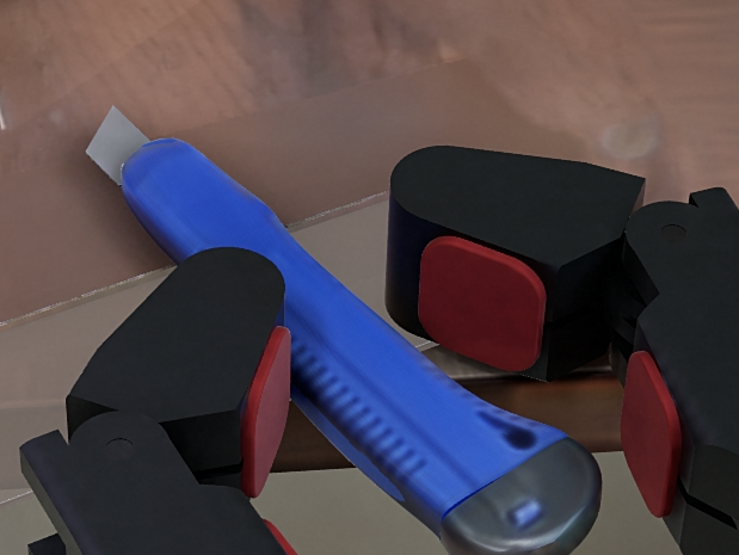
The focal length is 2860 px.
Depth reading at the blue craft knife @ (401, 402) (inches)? about 25.0 inches
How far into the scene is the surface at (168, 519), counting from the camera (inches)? about 22.5 inches
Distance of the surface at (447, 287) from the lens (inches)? about 25.3 inches
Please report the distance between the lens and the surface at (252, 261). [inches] about 24.6 inches
